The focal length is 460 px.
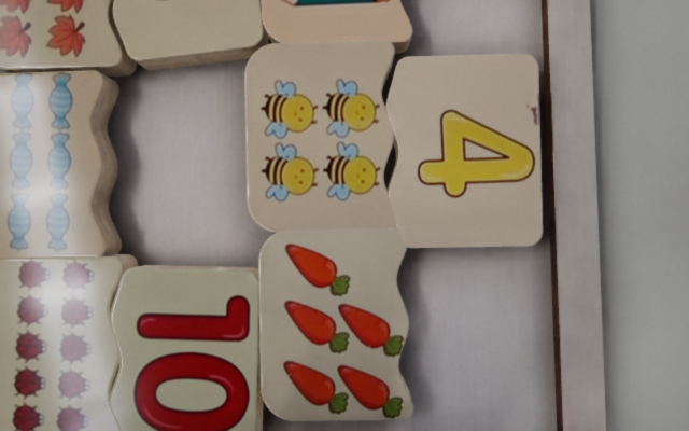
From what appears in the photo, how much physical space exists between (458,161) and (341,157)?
0.070ft

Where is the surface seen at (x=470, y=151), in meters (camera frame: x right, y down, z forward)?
(0.023, -0.012, 0.084)

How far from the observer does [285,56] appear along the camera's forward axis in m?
0.086

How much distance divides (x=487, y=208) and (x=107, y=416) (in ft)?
0.264

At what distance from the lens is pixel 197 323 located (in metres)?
0.085

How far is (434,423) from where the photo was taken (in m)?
0.090

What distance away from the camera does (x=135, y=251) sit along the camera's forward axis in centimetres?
9.3

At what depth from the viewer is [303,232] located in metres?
0.085

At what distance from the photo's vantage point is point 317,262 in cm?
8.5

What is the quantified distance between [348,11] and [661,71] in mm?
64

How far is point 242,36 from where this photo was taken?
86 mm

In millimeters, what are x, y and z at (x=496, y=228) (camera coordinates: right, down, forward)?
(28, 2, 84)

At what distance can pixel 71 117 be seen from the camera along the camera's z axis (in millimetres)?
87
